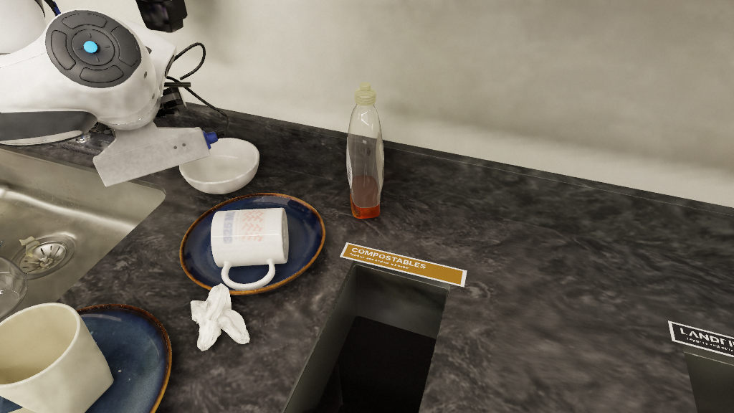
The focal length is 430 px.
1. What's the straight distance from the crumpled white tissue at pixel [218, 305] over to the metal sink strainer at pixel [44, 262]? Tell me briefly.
It comes to 544 millimeters.
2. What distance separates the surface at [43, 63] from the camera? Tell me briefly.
Close to 363 millimeters.
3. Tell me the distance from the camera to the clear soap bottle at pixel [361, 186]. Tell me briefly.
Roughly 656 millimeters.
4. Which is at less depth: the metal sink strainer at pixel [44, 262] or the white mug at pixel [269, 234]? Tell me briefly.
The white mug, by the look of it.
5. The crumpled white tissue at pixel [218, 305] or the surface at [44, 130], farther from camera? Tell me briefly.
Looks like the crumpled white tissue at pixel [218, 305].
